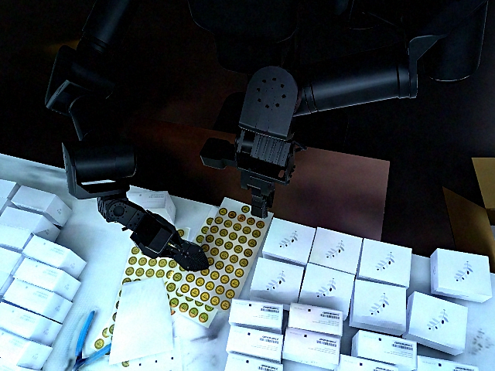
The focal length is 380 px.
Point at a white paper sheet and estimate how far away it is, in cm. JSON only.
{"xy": [140, 327], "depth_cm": 83.5}
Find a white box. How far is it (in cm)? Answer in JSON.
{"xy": [22, 349], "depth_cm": 75.1}
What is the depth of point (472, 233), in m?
1.441
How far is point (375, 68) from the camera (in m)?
0.533
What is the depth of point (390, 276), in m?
0.810
